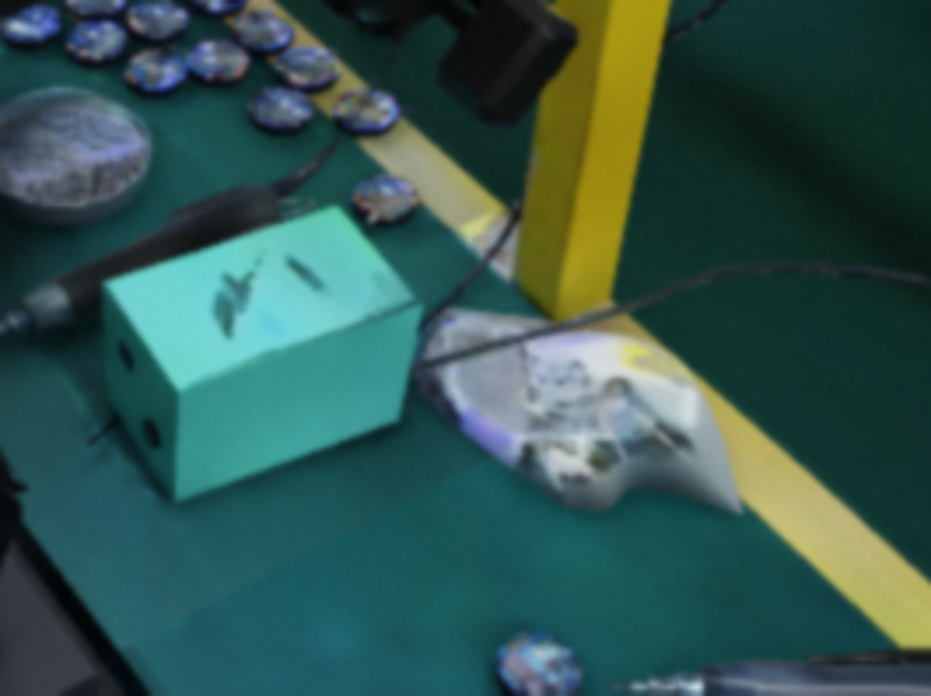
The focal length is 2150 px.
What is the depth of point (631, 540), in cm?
122.9
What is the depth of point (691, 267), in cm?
140.7
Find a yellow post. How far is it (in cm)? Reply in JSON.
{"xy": [586, 127], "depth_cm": 124.7}
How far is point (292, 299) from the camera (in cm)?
122.8
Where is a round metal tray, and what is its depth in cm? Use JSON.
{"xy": [43, 117], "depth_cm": 148.5}
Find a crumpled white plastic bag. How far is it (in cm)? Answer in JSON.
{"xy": [558, 435], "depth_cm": 125.7}
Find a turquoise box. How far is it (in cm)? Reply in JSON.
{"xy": [225, 389], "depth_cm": 119.3}
